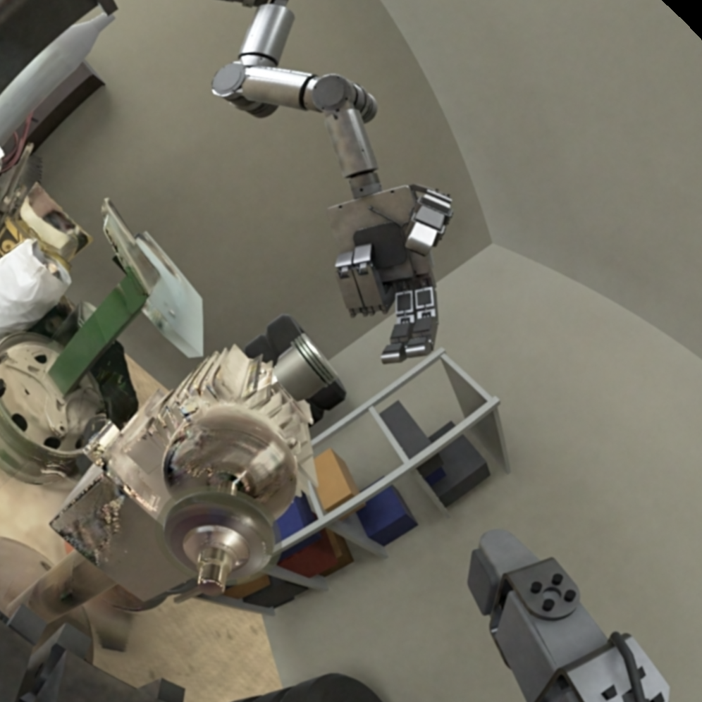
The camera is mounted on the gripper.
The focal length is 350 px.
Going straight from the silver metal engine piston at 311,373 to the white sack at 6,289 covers 1.541m.
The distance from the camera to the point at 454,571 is 1.510m.
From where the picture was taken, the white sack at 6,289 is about 0.952m away.
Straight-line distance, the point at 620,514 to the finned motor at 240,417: 1.906m.
